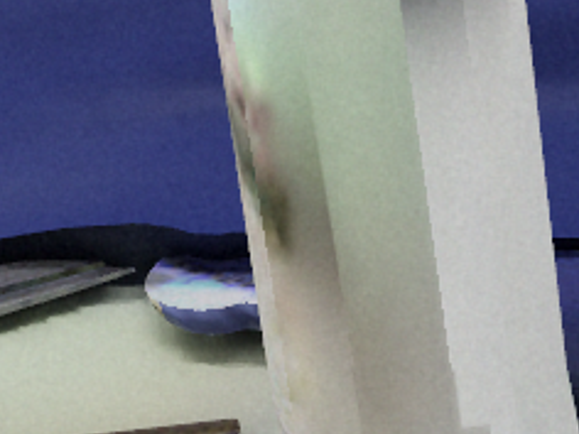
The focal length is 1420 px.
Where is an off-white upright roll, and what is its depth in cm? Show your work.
Pixel: (430, 346)
Edges: (252, 262), (549, 221)
Span in the image = √((549 - 252)² + (262 - 221)²) = 300 px
Real span ≈ 6.2 cm
Distance from the camera = focal length · real span / span in the image = 1420 · 6.2 / 300 = 29.3 cm
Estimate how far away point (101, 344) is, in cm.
45.4
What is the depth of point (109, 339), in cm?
45.7
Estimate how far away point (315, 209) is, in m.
0.275
